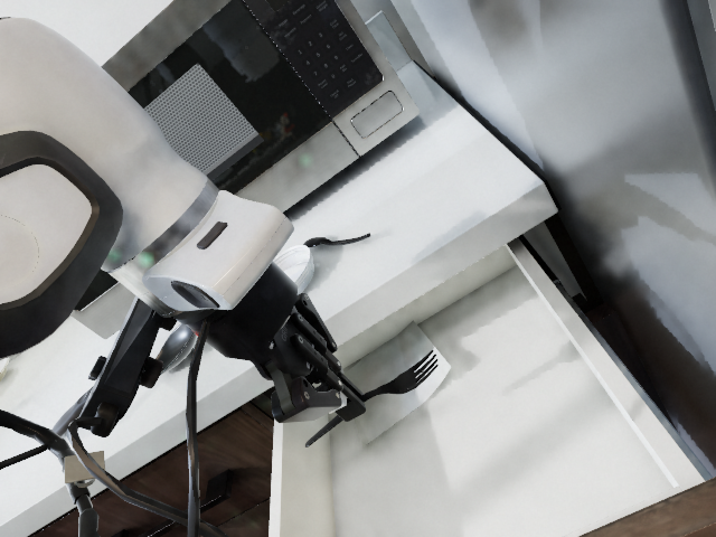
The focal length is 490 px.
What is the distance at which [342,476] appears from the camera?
0.541 meters

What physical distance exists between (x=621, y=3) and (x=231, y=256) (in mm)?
202

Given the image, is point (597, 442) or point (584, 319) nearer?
point (597, 442)

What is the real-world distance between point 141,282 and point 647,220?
0.955ft

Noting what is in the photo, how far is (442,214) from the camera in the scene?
495mm

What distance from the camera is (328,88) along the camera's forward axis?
0.621m

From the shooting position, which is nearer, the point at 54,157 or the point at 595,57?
the point at 595,57

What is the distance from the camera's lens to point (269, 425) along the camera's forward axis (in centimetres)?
58.5

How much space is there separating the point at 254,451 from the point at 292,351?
11.67 inches

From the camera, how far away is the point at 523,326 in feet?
1.748

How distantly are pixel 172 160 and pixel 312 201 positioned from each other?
44.2 centimetres

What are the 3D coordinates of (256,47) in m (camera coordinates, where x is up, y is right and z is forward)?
(0.264, -0.121, 0.587)

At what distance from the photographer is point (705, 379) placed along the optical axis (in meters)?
0.361

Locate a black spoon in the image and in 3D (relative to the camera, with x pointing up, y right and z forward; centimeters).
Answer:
[318, 241], at (3.3, -4.8, 60.1)

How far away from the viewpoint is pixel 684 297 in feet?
0.949

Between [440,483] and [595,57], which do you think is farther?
[440,483]

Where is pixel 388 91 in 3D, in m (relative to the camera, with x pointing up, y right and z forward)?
(0.228, 0.040, 0.633)

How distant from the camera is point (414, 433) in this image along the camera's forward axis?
20.56 inches

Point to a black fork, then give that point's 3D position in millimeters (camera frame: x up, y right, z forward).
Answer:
(399, 387), at (-102, 36, 420)
